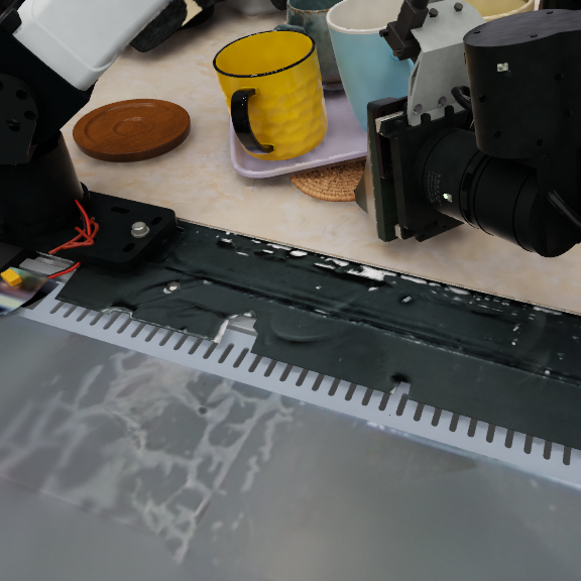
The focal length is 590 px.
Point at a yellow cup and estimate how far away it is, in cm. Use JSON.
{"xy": [268, 88], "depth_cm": 48.5}
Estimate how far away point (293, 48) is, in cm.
54.3
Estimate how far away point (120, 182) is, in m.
0.528
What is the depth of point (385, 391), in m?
0.363
